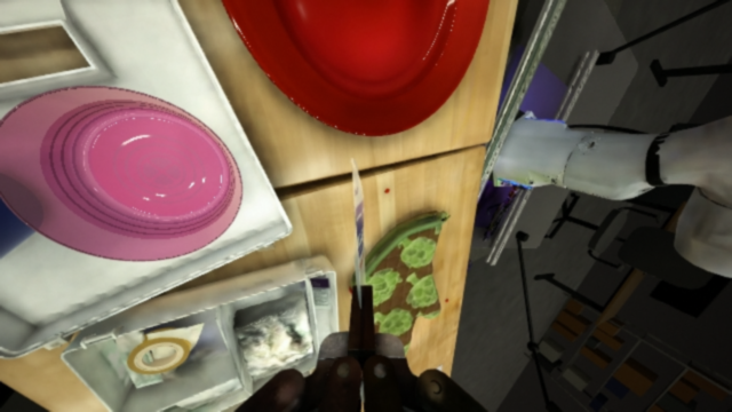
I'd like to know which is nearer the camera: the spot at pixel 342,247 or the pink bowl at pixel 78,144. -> the pink bowl at pixel 78,144
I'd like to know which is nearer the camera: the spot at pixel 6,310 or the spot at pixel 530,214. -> the spot at pixel 6,310
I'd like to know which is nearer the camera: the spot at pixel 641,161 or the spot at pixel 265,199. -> the spot at pixel 265,199
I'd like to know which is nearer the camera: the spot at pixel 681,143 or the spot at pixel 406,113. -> the spot at pixel 406,113
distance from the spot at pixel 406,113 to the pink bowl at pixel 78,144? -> about 27 centimetres
